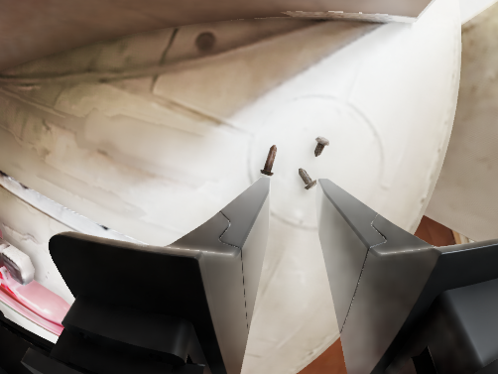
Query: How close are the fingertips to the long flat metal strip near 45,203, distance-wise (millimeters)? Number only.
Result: 162
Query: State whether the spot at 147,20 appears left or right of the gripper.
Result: left
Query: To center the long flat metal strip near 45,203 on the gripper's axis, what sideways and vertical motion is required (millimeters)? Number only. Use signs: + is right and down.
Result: (-158, 30)
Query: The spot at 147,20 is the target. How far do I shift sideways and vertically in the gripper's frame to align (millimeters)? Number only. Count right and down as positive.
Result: (-72, -70)
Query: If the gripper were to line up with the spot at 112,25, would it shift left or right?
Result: left
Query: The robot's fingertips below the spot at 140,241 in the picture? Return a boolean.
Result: false
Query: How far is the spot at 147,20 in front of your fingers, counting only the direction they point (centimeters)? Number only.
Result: 4.0
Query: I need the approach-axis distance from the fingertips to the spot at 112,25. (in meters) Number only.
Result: 0.037
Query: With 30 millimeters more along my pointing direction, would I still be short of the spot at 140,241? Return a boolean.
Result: false
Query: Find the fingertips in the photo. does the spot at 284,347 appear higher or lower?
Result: lower
